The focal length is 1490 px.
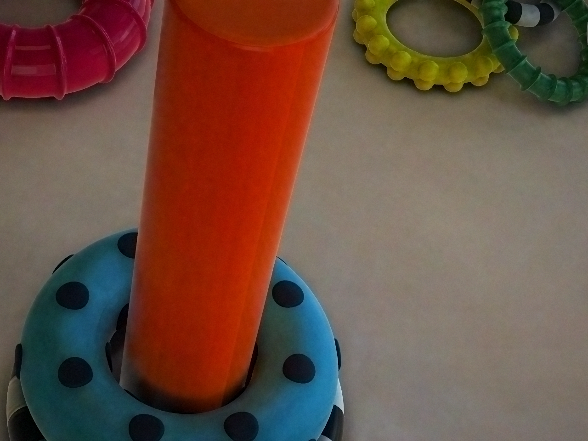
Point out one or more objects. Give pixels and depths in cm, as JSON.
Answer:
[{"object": "yellow green ring", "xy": [442, 72], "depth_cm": 58.8}]

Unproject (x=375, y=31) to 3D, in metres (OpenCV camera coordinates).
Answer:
(0.033, -0.076, 0.596)

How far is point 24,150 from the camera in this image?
54.5 cm

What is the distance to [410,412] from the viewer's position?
0.497 metres

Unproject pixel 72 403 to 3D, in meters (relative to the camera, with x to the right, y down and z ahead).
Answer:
(-0.063, 0.052, 0.422)

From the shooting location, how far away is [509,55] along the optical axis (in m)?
0.579

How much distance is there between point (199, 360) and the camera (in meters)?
0.416

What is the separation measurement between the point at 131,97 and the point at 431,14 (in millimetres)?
137

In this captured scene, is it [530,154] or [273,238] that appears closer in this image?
[273,238]

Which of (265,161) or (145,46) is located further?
(145,46)

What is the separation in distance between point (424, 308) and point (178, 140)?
195 mm

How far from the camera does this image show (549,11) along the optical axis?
611 millimetres

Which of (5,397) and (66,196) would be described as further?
(66,196)

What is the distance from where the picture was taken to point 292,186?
1.237ft

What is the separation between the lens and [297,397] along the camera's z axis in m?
0.434

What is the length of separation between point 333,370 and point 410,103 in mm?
170

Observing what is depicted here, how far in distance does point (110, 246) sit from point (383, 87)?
0.174 meters

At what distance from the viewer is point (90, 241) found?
52.4 cm
